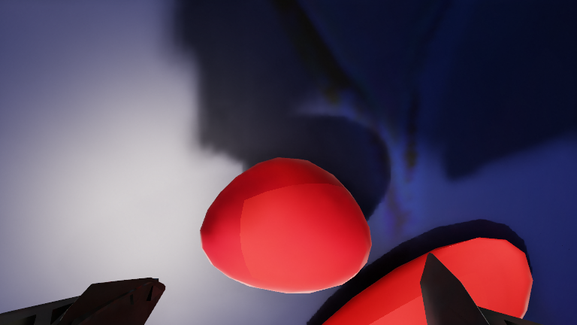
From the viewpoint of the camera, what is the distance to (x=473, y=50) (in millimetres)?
160

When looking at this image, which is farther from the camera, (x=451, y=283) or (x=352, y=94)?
(x=352, y=94)

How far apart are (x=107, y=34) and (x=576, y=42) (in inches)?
5.35

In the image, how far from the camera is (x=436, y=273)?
0.381 feet

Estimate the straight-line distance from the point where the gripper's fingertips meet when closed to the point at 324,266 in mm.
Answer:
11

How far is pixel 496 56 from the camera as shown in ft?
0.526

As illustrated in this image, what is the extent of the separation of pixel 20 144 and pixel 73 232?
0.031 m

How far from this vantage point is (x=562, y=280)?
17.7 cm

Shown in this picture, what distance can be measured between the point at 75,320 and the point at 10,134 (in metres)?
0.098

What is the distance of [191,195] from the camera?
0.562 ft

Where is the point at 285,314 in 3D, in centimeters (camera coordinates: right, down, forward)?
(-0.1, 5.0, 18.1)

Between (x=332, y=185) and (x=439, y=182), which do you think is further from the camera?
(x=439, y=182)

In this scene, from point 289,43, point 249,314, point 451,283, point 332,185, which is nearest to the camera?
point 451,283

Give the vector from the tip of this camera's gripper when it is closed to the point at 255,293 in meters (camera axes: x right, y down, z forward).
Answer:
(-0.011, 0.016, 0.053)

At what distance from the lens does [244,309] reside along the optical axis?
180 millimetres

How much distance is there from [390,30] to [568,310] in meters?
0.108

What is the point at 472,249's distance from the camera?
0.164 metres

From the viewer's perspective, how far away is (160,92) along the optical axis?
164 millimetres

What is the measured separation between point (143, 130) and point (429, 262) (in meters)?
0.093

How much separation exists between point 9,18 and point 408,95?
11.8 cm

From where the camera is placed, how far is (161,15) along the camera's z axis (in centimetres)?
15.8

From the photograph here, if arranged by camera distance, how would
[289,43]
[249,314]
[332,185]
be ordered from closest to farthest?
[332,185], [289,43], [249,314]

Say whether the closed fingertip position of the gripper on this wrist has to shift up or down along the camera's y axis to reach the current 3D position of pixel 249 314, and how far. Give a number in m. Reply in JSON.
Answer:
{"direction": "down", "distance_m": 0.023}

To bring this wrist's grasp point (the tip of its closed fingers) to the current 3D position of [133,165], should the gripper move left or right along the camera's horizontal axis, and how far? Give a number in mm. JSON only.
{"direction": "left", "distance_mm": 48}

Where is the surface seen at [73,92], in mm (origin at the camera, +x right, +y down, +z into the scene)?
(-64, -21, 164)

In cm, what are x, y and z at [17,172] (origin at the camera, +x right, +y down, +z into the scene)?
(-8.4, 0.3, 17.0)
